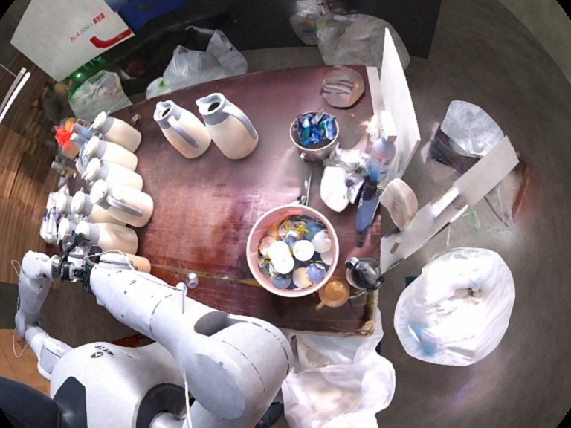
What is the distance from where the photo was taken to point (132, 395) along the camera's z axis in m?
0.29

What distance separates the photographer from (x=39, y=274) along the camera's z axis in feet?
1.28

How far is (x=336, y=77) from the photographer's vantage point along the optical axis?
2.667ft

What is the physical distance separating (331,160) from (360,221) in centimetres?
19.7

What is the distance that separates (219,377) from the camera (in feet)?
0.59

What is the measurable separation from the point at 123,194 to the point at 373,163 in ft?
2.71

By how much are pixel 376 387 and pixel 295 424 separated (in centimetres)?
31.7

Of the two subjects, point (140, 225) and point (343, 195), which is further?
point (140, 225)

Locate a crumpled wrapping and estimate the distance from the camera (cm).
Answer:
(356, 174), 66.6 cm

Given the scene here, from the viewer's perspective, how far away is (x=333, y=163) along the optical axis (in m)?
0.69

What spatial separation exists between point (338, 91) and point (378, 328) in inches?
32.50

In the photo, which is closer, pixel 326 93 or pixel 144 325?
pixel 144 325

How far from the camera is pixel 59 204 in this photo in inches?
27.76

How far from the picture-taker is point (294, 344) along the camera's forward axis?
84.1 centimetres

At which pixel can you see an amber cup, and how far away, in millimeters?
[329,290], 633 millimeters

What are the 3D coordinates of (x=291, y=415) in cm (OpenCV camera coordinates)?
(2.2, 71.0, 62.5)

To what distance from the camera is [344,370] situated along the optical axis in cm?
61.5

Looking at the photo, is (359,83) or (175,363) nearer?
(175,363)

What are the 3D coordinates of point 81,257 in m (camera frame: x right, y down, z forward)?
(-0.889, 0.189, 0.756)

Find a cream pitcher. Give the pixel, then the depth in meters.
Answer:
[219,117], 0.631 meters
